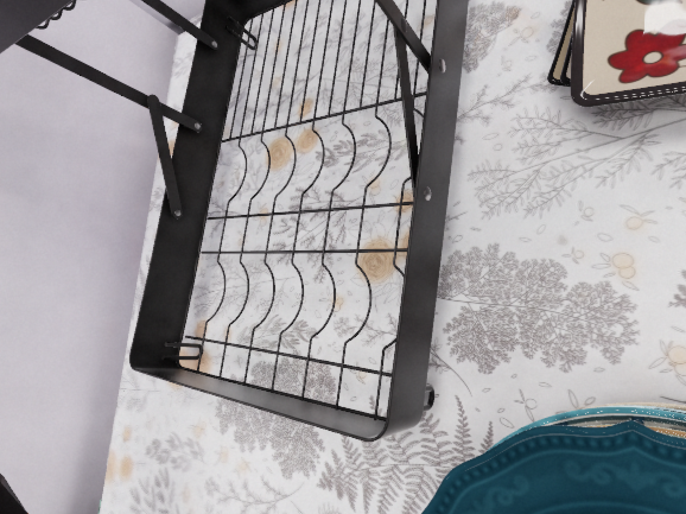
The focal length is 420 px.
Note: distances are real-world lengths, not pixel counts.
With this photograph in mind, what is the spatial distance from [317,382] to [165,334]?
0.172 meters

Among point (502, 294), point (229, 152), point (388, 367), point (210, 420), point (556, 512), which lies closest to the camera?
point (556, 512)

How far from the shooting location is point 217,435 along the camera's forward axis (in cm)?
42.5

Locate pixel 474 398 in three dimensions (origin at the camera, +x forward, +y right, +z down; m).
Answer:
(0.281, 0.090, 0.097)

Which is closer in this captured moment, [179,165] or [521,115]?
[521,115]

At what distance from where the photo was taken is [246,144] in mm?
498

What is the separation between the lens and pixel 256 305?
16.95 inches

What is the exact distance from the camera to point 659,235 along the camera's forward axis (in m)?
0.237

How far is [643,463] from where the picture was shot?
155 mm

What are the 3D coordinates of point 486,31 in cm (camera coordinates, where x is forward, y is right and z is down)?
(33.7, 11.6, -18.1)

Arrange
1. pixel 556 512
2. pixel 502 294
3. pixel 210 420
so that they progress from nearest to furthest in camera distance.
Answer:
pixel 556 512 < pixel 502 294 < pixel 210 420

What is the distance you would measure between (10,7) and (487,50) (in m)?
0.300

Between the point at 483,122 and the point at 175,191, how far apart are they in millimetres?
300

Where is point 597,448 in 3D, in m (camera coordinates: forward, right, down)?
(0.164, 0.105, 0.079)

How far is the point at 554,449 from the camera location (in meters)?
0.172

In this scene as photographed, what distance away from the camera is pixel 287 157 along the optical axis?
0.450 m

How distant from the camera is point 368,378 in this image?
0.335 metres

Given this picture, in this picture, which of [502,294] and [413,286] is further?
[502,294]

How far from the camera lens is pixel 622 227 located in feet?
0.817

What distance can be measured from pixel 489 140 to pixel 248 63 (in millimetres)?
344

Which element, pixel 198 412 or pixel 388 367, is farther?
pixel 198 412

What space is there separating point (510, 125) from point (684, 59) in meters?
0.110

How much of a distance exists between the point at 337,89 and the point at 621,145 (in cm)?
26.5
